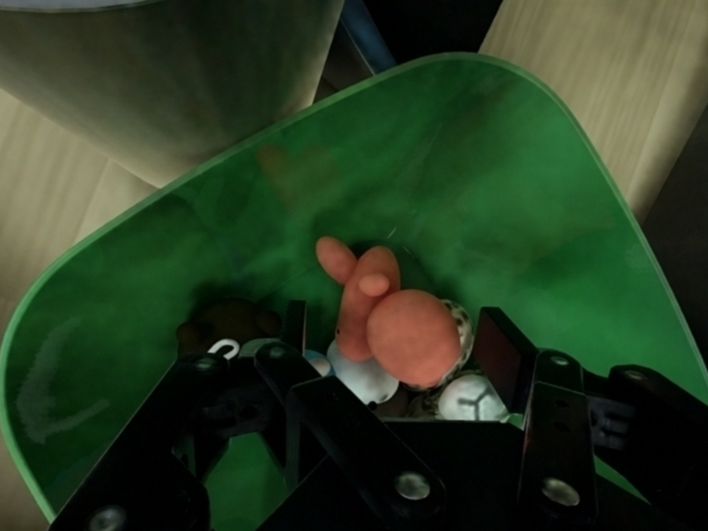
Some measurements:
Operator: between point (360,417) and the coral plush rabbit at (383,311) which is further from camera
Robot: the coral plush rabbit at (383,311)
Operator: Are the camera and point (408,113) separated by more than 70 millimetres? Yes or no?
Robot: yes
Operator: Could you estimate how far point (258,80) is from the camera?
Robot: 88 millimetres
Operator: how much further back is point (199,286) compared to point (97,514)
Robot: 106 millimetres
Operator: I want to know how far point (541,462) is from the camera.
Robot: 81 millimetres
